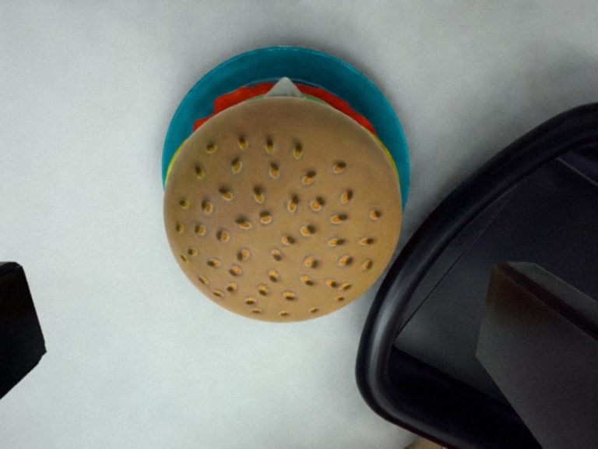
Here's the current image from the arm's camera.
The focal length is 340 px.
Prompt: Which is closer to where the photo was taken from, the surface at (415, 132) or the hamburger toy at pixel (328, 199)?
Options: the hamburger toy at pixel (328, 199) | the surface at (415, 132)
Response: the hamburger toy at pixel (328, 199)

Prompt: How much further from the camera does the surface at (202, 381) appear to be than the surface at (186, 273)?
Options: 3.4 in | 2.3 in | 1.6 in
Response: 3.4 in

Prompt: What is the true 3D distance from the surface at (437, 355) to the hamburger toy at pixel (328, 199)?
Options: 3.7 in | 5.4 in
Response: 5.4 in

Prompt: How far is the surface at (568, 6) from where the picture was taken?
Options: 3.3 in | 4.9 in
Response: 4.9 in

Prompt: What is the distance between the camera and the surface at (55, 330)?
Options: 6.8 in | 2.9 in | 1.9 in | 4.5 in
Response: 6.8 in

